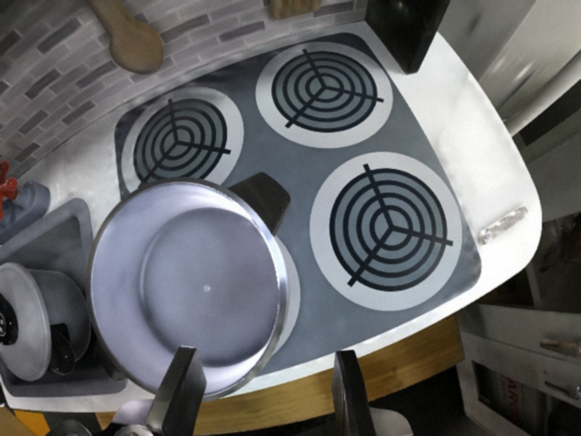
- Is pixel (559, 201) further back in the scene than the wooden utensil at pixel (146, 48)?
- yes
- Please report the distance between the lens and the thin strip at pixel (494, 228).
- It's 18.0 centimetres away.
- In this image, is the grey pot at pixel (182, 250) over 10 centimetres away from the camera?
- yes
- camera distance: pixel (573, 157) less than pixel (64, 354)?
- no
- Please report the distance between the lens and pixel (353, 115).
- 21.1 centimetres.
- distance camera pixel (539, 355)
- Roughly 41.6 centimetres from the viewpoint.
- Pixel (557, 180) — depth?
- I'd say 32.2 centimetres.
